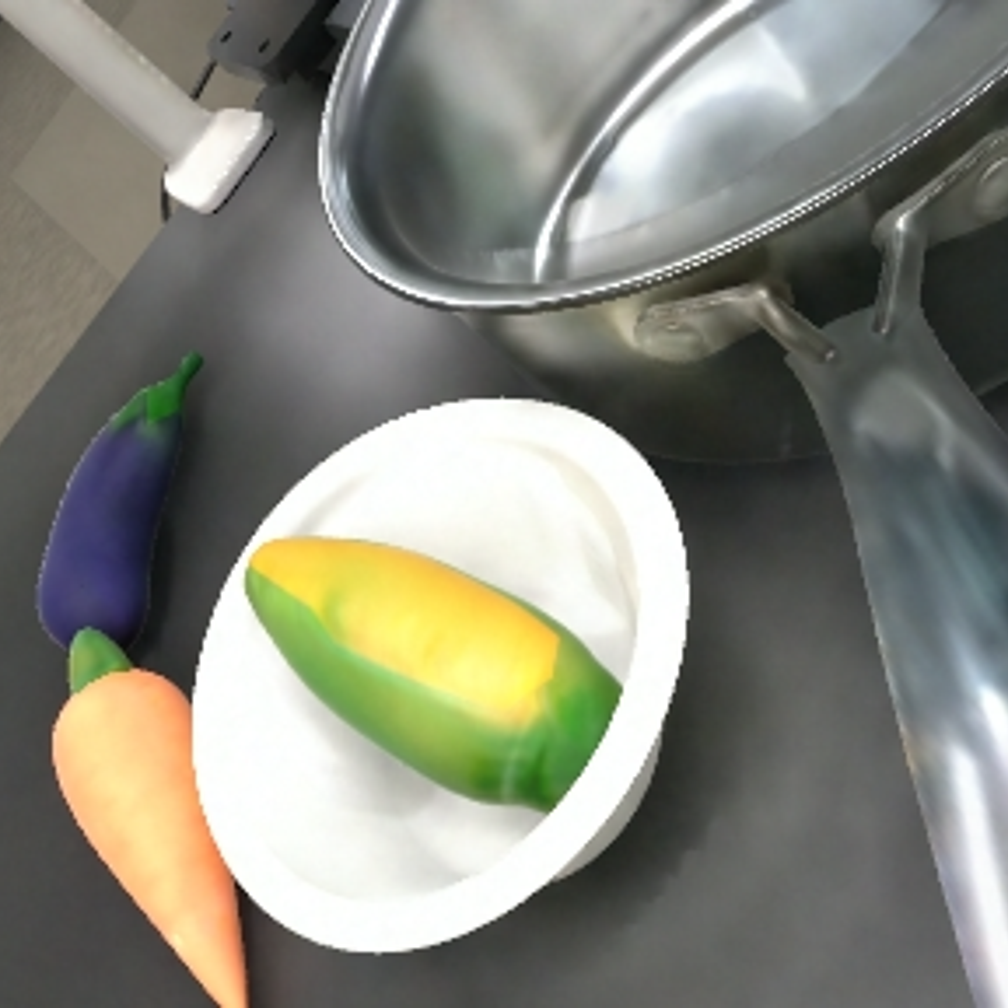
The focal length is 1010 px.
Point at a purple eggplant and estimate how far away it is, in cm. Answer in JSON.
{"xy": [148, 442], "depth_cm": 36.3}
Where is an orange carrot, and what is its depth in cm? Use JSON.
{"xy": [117, 705], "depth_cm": 27.3}
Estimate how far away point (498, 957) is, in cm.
21.1
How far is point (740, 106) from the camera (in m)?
0.272
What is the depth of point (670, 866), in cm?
19.7
